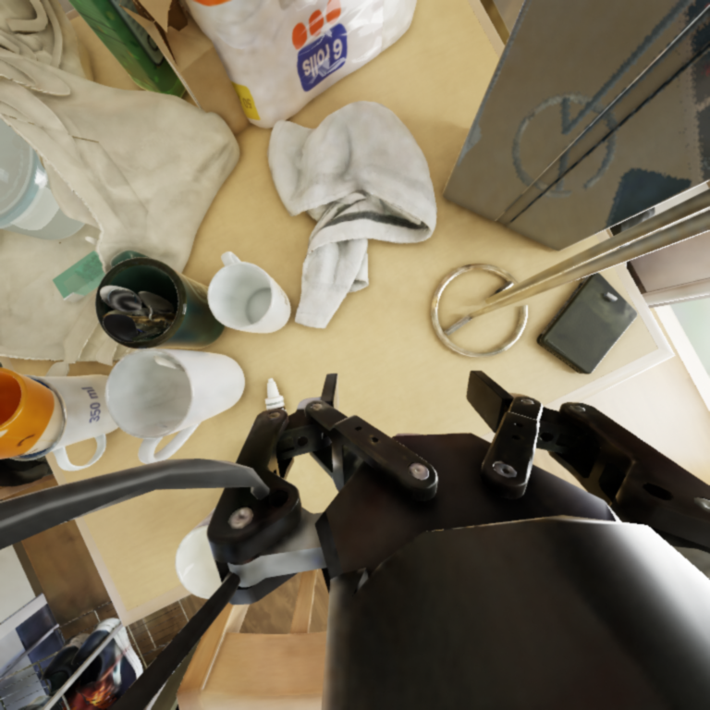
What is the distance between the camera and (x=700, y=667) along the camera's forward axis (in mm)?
24

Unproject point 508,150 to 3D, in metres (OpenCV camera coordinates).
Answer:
(0.157, -0.209, 0.247)

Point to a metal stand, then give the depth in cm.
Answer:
(615, 242), 16.4 cm

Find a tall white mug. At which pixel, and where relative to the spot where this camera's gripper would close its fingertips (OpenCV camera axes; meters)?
[161, 393], offset (-0.271, 0.032, 0.127)

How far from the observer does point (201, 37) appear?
0.270 m

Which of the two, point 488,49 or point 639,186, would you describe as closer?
point 639,186

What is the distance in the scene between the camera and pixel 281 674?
26.9 cm

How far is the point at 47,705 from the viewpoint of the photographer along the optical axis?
26.81 inches

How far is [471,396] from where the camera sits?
15.4 cm

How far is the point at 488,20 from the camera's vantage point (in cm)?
35.6

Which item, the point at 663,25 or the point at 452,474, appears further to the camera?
the point at 663,25

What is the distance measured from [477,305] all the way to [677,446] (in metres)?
1.536

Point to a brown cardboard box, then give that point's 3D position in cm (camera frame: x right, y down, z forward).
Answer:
(177, 51), at (-19.8, -33.9, 27.1)

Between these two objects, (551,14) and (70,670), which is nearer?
(551,14)

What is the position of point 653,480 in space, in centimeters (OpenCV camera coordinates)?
(8.8, 3.7, 7.2)

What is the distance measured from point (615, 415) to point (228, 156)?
1641mm

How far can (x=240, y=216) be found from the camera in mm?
361

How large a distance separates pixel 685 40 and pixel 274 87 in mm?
383

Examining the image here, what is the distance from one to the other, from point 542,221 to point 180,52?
1.530ft

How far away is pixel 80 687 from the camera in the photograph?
2.587 feet
